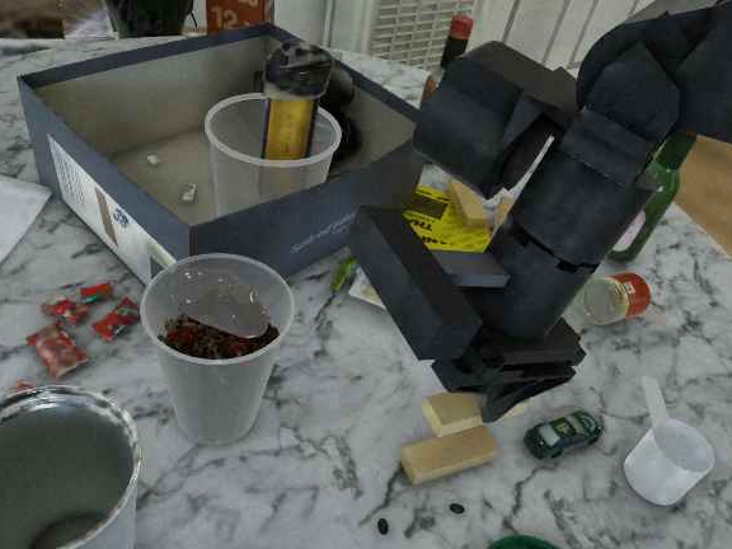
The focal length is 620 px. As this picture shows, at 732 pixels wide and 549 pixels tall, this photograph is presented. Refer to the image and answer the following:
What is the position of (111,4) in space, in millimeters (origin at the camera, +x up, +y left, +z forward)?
(451, 426, 1022)

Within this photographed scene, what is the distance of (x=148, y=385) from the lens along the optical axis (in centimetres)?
48.9

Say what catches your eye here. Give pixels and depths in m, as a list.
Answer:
- clear wrapper [223, 306]: 0.417 m
- small jar [611, 298]: 0.603 m
- translucent plastic cup [237, 392]: 0.405 m
- dark green toy car [561, 428]: 0.506 m

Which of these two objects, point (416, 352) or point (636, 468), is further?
point (636, 468)

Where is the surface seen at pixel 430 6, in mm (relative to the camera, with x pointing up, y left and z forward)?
(703, -168, 1642)

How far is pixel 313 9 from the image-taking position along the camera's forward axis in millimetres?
1636

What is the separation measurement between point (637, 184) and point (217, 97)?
579 millimetres

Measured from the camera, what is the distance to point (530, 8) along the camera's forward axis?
2118mm

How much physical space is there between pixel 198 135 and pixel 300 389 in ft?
1.283

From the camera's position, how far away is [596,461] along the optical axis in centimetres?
51.4

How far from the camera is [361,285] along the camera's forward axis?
23.40 inches

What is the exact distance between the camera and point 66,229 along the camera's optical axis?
1.973ft

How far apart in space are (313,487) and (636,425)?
290 millimetres

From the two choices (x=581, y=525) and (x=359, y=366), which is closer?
(x=581, y=525)

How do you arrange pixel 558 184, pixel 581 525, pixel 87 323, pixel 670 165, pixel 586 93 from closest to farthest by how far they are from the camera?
1. pixel 586 93
2. pixel 558 184
3. pixel 581 525
4. pixel 87 323
5. pixel 670 165

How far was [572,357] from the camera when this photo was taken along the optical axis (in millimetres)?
376

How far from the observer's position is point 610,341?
2.039 ft

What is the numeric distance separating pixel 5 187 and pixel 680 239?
0.770m
